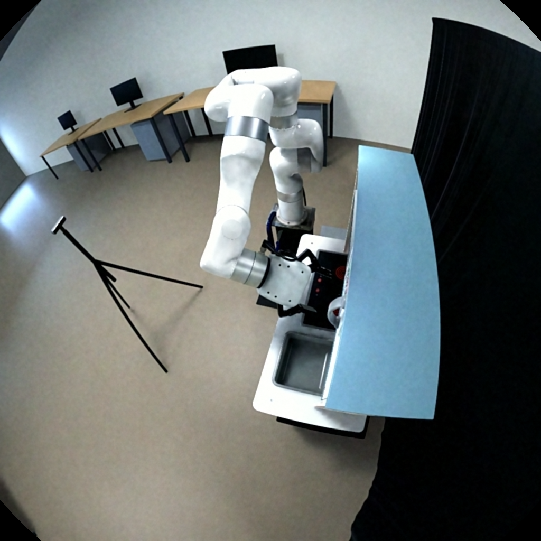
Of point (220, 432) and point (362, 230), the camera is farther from point (220, 432).
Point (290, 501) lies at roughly 91.6 centimeters from the camera.
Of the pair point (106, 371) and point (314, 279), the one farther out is point (106, 371).
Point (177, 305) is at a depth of 168.4 centimeters.
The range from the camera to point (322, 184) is 219.4 centimeters.
